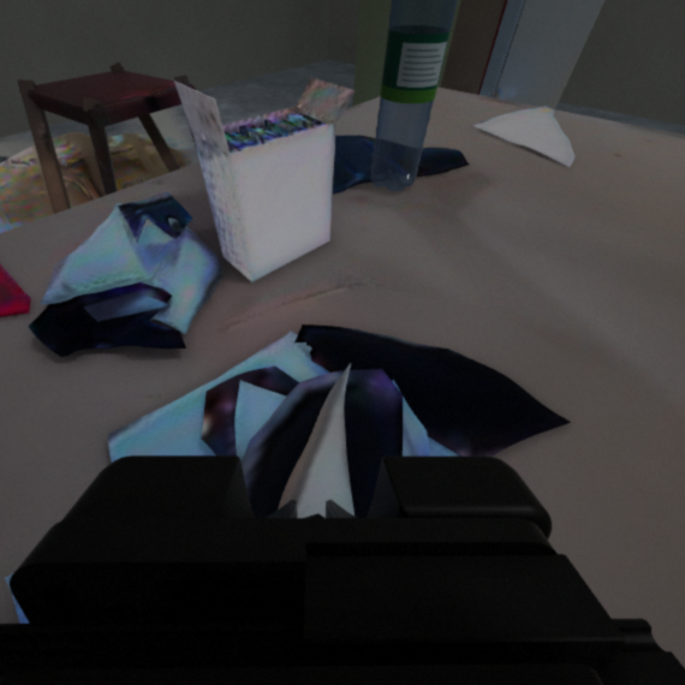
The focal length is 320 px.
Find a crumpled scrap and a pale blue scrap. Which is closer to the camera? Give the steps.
Crumpled scrap: pixel (177, 268), depth ≈ 31.1 cm
Pale blue scrap: pixel (236, 427), depth ≈ 20.2 cm
Depths: 20.2 < 31.1
Closer: pale blue scrap
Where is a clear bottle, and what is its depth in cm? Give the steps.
Location: (399, 142)
Endpoints: (381, 82), (436, 94)
Size in the image = √((436 − 381)² + (94 − 82)²) = 56 px
Physical size ≈ 6.5 cm
Depth = focal length × physical size / size in the image = 320 × 6.5 / 56 = 37.1 cm
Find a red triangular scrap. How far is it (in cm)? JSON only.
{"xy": [3, 298], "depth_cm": 30.7}
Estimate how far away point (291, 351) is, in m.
0.25
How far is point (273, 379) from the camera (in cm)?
22.8
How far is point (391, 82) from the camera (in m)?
0.36
